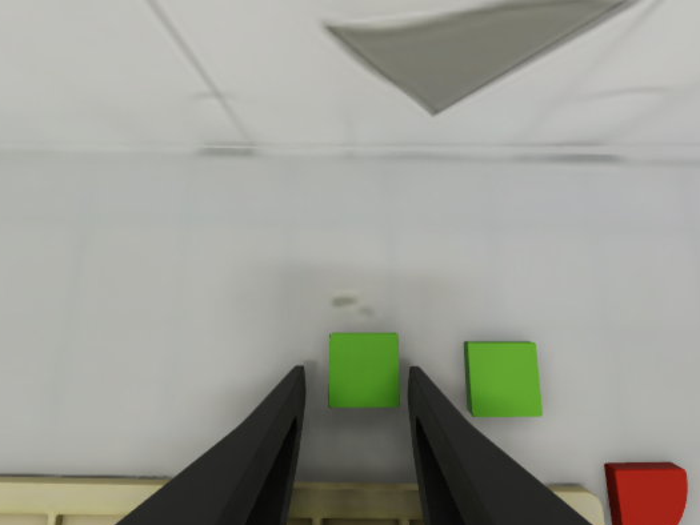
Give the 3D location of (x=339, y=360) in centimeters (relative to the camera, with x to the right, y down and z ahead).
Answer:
(-0.3, 4.0, 10.8)

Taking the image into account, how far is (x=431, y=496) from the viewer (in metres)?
0.078

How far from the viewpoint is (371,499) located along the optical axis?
0.328 ft

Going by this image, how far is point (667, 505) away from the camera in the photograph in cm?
9.6

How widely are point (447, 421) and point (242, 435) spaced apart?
0.045 metres

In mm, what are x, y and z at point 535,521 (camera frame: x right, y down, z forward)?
(27, 40, 43)

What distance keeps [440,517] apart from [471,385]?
0.040 meters

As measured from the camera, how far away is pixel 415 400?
0.091 meters

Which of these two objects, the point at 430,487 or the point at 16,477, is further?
the point at 16,477

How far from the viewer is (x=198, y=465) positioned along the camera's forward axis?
56mm

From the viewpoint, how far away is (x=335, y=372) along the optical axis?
10.7 cm

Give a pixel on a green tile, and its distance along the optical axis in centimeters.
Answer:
[362,383], 10.6 centimeters

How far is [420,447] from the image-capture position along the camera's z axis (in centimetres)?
8.6

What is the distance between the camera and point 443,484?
8.0cm

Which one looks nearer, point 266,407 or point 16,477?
point 266,407

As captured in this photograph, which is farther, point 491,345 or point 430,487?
point 491,345

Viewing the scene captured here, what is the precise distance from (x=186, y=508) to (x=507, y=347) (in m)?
0.101
